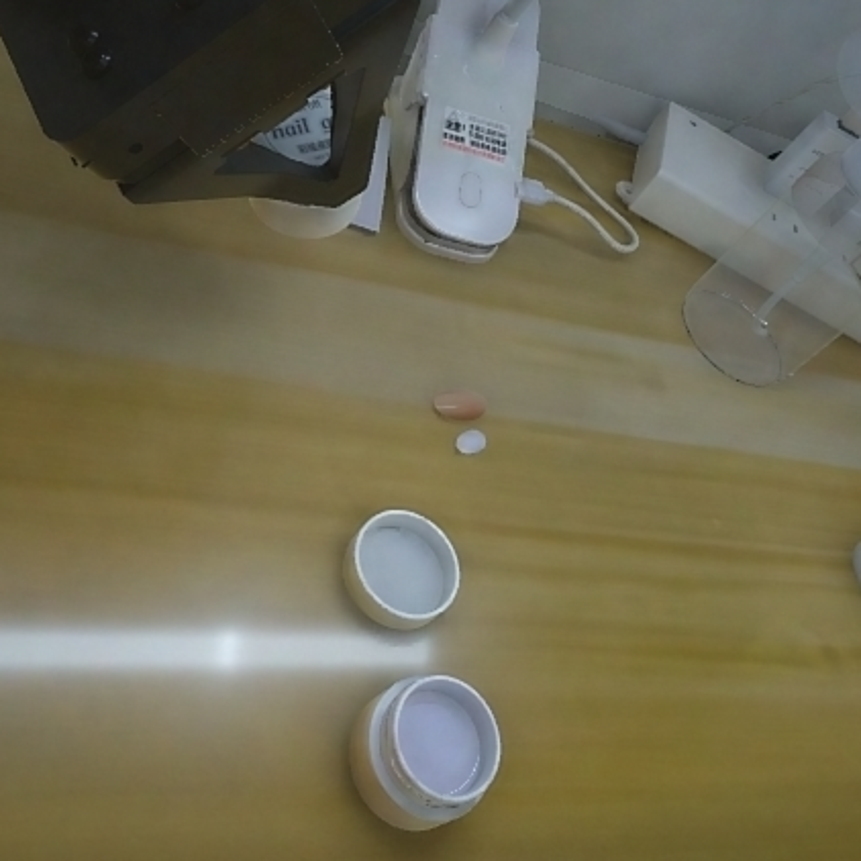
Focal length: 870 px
- Quick one: is the open white gel pot @ column 425, row 749 under 0.02 meters wide? Write 1 for yes and 0 for no.
- 0
- For my depth test, please say which of the white power strip @ column 676, row 184 and the clear pump bottle @ column 790, row 262 is the farther object.
- the white power strip
- Hey, how wide's the white lid @ column 402, row 560?
- 0.032 meters
- Let me know the depth of the white lid @ column 402, row 560.
- 0.258 meters
- Of the two, the white desk lamp @ column 466, row 133 and the open white gel pot @ column 425, row 749, which one is farther back?
- the white desk lamp
